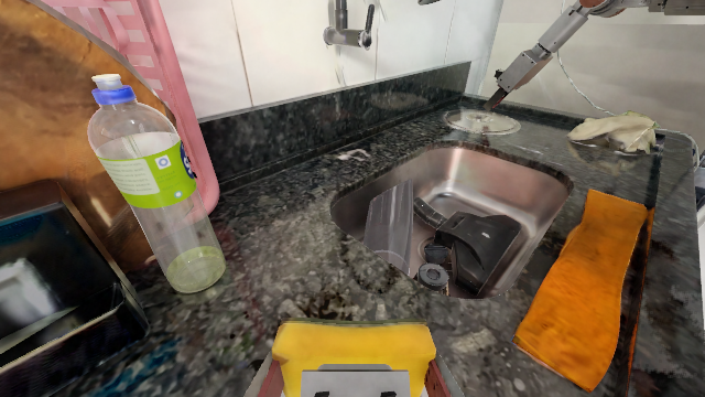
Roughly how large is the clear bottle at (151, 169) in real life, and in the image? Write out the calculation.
True size ≈ 22.7 cm
Endpoints: (97, 75), (215, 281)
Apparent size = √((215 - 97)² + (281 - 75)²) = 237 px
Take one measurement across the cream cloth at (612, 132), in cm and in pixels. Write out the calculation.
True size ≈ 8.0 cm
Endpoints: (609, 147), (617, 114)
Apparent size = √((617 - 609)² + (147 - 114)²) = 34 px
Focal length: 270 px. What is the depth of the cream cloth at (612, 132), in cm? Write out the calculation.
Depth = focal length × true size / apparent size = 270 × 8.0 / 34 = 63.5 cm
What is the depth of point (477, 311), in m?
0.30
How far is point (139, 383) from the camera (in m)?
0.24
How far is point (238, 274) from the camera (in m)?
0.35
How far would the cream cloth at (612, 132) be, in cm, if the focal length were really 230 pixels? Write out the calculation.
Depth = focal length × true size / apparent size = 230 × 8.0 / 34 = 54.1 cm
